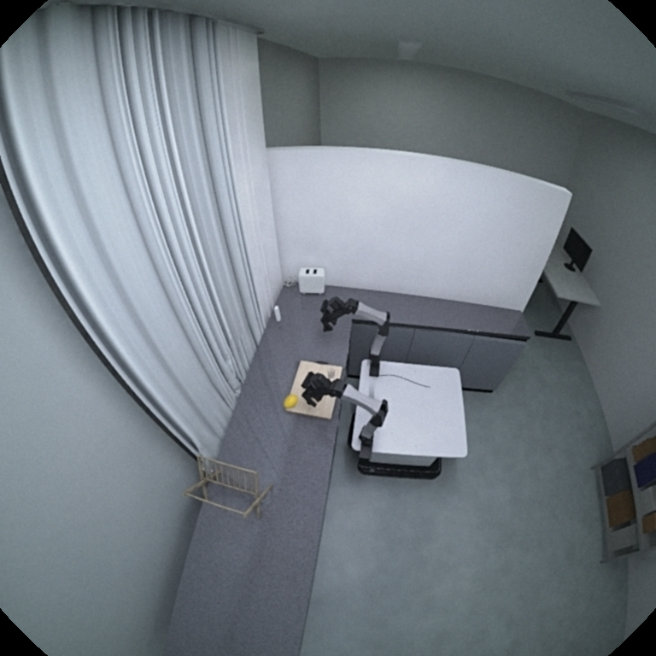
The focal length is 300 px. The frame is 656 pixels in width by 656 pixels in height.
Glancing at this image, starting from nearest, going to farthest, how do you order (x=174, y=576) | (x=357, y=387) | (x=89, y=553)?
(x=89, y=553) → (x=174, y=576) → (x=357, y=387)

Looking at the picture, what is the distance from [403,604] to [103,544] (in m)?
1.961

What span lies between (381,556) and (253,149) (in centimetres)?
292.9

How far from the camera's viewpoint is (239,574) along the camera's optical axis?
1.040 m

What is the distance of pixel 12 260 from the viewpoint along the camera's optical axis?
0.425 metres

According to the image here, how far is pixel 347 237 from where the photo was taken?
2.169 metres

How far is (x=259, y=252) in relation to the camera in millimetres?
1948

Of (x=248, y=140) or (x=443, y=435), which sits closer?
(x=248, y=140)

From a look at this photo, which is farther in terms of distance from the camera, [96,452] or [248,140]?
[248,140]

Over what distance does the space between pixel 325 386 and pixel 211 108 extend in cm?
139.1

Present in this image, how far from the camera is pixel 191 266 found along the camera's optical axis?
45.52 inches

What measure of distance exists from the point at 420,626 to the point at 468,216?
9.824ft

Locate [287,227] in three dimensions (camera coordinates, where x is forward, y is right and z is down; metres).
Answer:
(2.198, -0.314, -0.776)

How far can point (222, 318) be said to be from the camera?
150.1 cm

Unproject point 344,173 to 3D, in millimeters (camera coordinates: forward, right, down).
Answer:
(1814, 112, -1036)

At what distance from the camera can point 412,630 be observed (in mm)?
1262

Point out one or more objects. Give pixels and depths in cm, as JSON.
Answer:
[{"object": "wooden rack", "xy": [258, 499], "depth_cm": 117.4}, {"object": "toaster", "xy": [310, 276], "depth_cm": 232.4}]

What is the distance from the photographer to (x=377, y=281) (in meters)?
2.412
